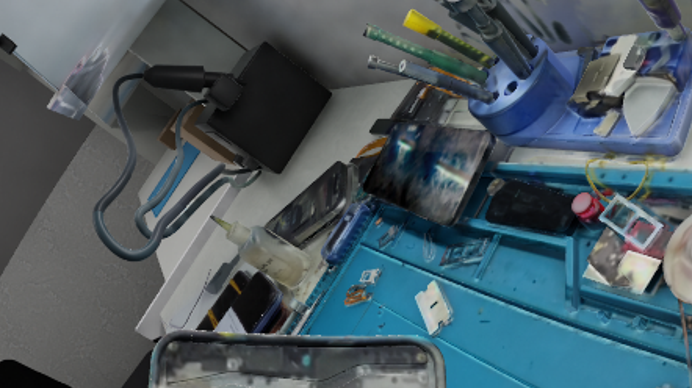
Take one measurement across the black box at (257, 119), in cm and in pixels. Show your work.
Physical size ≈ 16.4 cm
Opposite edges: (234, 153), (295, 65)
Apparent size = √((295 - 234)² + (153 - 65)²) = 107 px
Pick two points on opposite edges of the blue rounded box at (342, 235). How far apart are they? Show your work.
Physical size ≈ 7.2 cm
Opposite edges: (319, 270), (363, 205)
Apparent size = √((363 - 319)² + (270 - 205)²) = 78 px
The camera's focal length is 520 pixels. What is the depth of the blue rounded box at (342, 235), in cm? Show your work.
Distance from the camera = focal length · physical size / apparent size = 520 · 7.2 / 78 = 48.0 cm
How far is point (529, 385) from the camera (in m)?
0.227
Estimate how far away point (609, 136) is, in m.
0.270
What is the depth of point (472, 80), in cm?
36.2
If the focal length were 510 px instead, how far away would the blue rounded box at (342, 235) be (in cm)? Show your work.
Distance from the camera = focal length · physical size / apparent size = 510 · 7.2 / 78 = 47.1 cm
